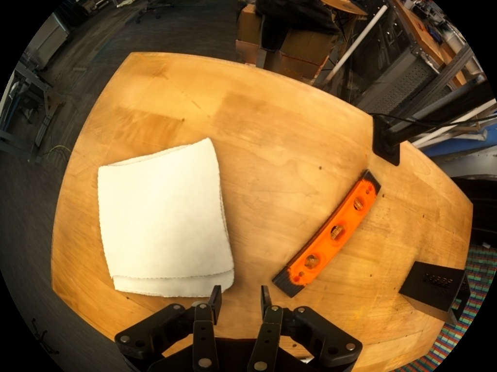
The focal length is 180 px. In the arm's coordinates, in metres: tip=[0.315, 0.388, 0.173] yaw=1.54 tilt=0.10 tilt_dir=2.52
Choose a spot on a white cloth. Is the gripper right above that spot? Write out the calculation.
White cloth: at (177, 242)
Where the gripper would land: (239, 269)
Gap right in the image: about -0.082 m
Gap up in the image: about 0.038 m
Image right, in the arm's axes = (cos(yaw), sin(yaw)) = (cos(1.54), sin(1.54)) = (0.031, 1.000)
Image up, in the arm's axes = (-sin(yaw), cos(yaw)) = (-1.000, 0.031)
Move = gap right * image right + gap up * image up = -0.082 * (0.031, 1.000) + 0.038 * (-1.000, 0.031) = (-0.041, -0.081) m
Goal = tip + move = (0.315, 0.388) + (-0.041, -0.081) = (0.274, 0.307) m
Length of the move = sqrt((-0.041)^2 + (-0.081)^2) = 0.091 m
Lined up (within 0.02 m)? 0.091 >= 0.02, so no
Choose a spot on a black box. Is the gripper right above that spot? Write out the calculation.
Black box: at (416, 289)
Where the gripper would land: (239, 269)
Gap right in the image: about 0.331 m
Gap up in the image: about -0.088 m
Image right, in the arm's axes = (cos(yaw), sin(yaw)) = (cos(1.54), sin(1.54)) = (0.031, 1.000)
Image up, in the arm's axes = (-sin(yaw), cos(yaw)) = (-1.000, 0.031)
Move = gap right * image right + gap up * image up = 0.331 * (0.031, 1.000) + (-0.088) * (-1.000, 0.031) = (0.098, 0.328) m
Goal = tip + move = (0.315, 0.388) + (0.098, 0.328) = (0.413, 0.716) m
Length of the move = sqrt(0.098^2 + 0.328^2) = 0.342 m
Lined up (within 0.02 m)? 0.342 >= 0.02, so no
